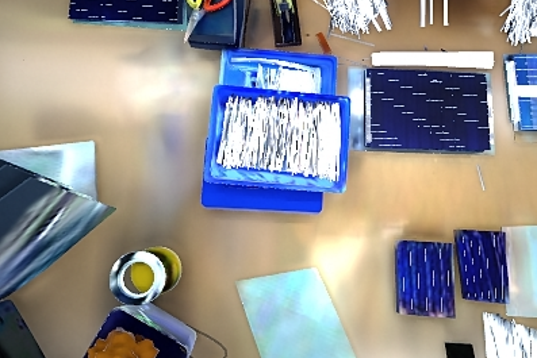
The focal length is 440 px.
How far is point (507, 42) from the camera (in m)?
1.230
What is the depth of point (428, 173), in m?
1.154
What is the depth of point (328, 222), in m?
1.116
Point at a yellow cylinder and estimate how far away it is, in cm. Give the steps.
Location: (164, 266)
Edges: (133, 251), (156, 297)
Span in the image = sqrt((156 - 133)^2 + (297 - 251)^2) = 51 px
Actual span ≈ 11.4 cm
Distance from the camera = focal length * actual span / span in the image = 440 * 11.4 / 51 = 98.4 cm
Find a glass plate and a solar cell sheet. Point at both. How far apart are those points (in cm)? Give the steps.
Glass plate: at (296, 315), depth ≈ 107.1 cm
Solar cell sheet: at (397, 93), depth ≈ 115.2 cm
Gap across the image ≈ 61.6 cm
Depth gap = 115.2 - 107.1 = 8.1 cm
Distance = sqrt(gap across the image^2 + depth gap^2) = sqrt(61.6^2 + 8.1^2) = 62.1 cm
